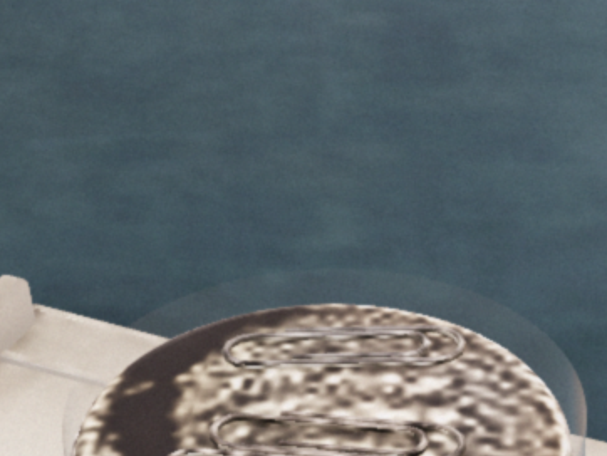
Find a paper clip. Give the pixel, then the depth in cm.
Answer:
(394,332), 25.0 cm

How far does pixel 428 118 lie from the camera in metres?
0.377

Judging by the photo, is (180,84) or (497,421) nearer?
(497,421)

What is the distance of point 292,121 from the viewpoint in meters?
0.378

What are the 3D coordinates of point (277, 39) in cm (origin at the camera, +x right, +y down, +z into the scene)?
(-0.5, -3.6, 40.7)

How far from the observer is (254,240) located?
1.123ft

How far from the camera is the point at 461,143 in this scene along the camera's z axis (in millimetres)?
369

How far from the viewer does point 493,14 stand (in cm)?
41.4

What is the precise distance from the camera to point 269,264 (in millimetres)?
336

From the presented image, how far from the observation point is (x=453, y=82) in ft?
1.276

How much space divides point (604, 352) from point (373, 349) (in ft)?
0.236

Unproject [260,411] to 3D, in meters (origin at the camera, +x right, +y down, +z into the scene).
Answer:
(-0.005, 0.021, 0.239)

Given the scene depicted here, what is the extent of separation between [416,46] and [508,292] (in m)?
0.090

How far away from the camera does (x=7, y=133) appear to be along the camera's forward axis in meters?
0.377

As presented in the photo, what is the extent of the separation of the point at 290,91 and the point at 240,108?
1.1cm

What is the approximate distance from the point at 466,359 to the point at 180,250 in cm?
10.2
